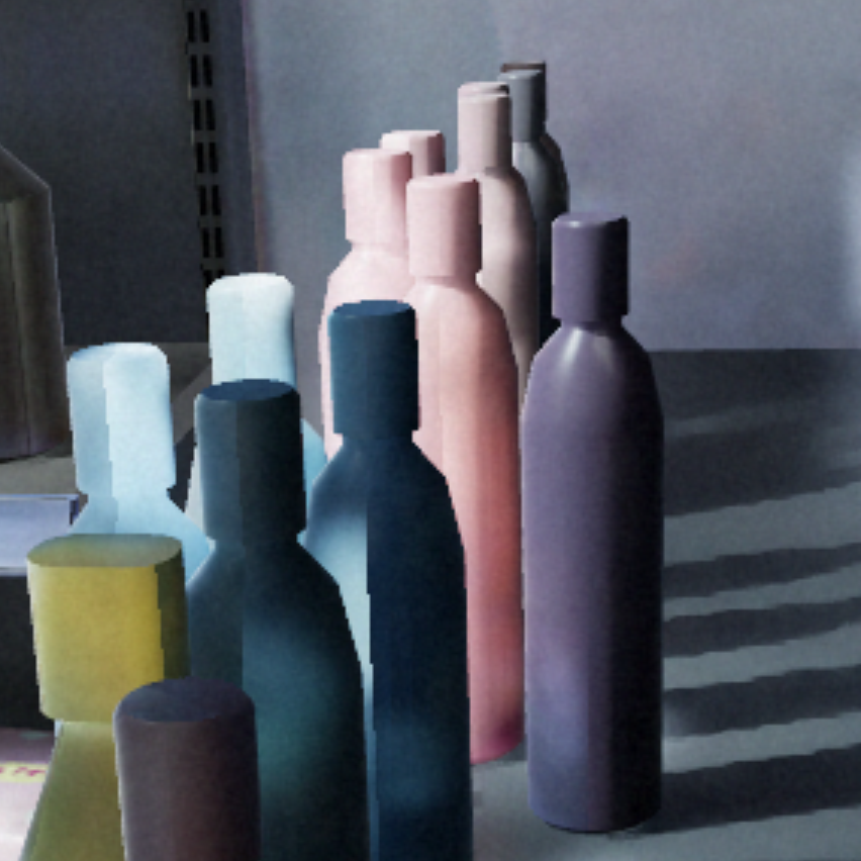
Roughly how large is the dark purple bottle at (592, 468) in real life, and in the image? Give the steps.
Actual size ≈ 19.1 cm
Opposite edges: (592, 212), (592, 835)
Size in the image = 835 - 212 = 623 px
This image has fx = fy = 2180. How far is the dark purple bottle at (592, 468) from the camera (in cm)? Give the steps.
Distance from the camera = focal length × actual size / size in the image = 2180 × 19.1 / 623 = 66.8 cm
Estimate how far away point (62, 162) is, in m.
1.314
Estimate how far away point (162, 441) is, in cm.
47.0
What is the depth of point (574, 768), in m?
0.673
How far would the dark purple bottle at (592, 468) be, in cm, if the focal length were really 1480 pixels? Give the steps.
Distance from the camera = focal length × actual size / size in the image = 1480 × 19.1 / 623 = 45.4 cm
